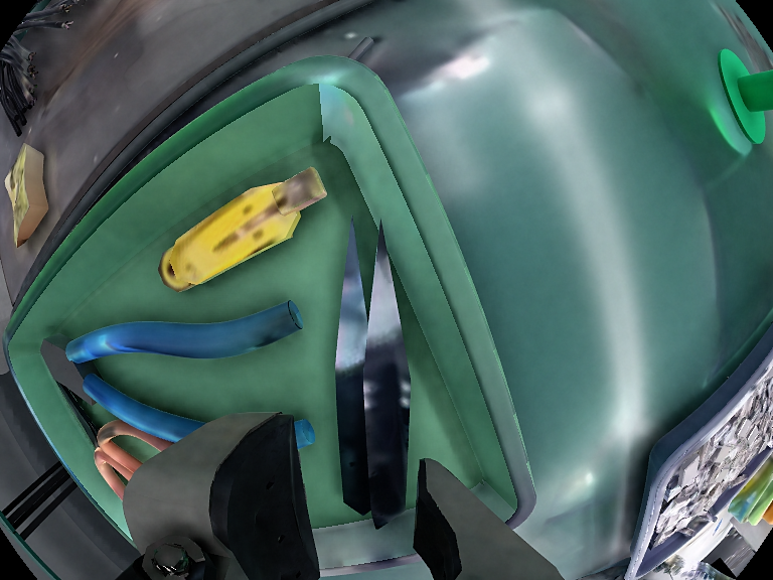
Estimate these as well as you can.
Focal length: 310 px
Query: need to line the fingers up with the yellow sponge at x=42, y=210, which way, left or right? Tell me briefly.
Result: Going by the photo, left.
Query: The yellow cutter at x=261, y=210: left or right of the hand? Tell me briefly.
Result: left
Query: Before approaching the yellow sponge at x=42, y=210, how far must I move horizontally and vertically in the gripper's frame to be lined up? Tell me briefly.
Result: Move 14.6 cm to the left and 8.2 cm up.
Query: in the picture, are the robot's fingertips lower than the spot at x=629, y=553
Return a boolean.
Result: False.
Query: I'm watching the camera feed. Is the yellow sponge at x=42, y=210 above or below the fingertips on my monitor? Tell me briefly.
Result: In the photo, the yellow sponge at x=42, y=210 is above the fingertips.
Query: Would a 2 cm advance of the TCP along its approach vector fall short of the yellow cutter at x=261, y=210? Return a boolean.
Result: false
